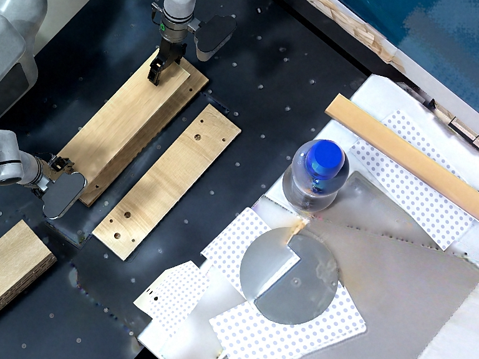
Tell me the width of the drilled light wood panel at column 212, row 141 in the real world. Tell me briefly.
Somewhere near 0.09 metres.

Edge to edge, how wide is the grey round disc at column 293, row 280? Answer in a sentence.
I'd estimate 0.19 metres.

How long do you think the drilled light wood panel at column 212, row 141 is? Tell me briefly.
Maybe 0.38 metres.

